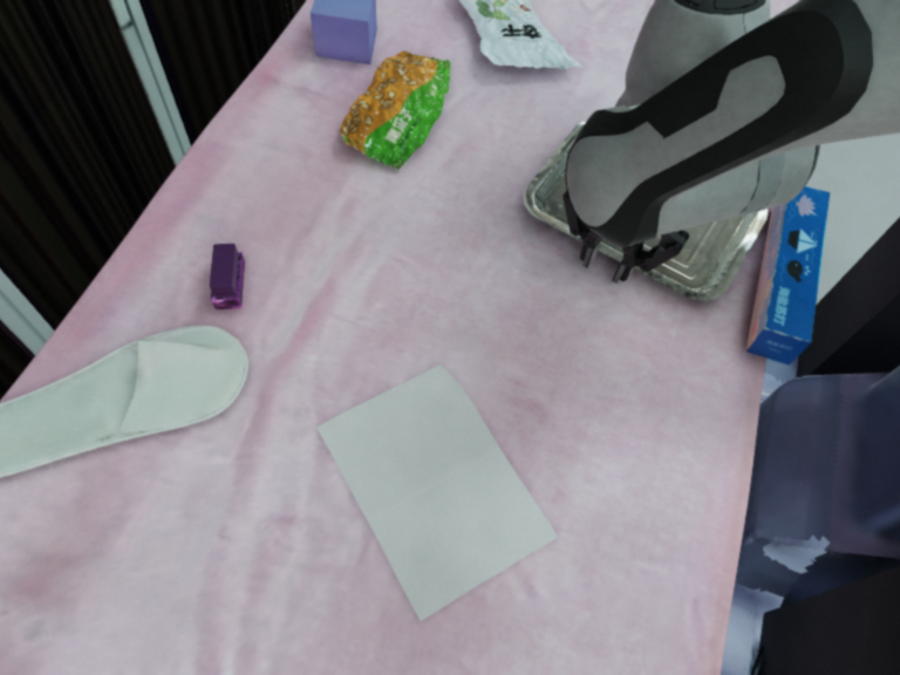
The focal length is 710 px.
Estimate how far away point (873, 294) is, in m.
0.960
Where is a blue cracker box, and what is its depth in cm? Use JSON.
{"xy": [795, 234], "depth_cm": 79.3}
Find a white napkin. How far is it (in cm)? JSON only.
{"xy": [422, 509], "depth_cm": 68.0}
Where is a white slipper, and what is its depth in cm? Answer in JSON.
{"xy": [196, 368], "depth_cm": 72.3}
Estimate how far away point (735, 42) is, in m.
0.372
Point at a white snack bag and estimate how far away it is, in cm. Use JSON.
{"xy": [530, 42], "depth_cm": 97.1}
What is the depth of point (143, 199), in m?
1.460
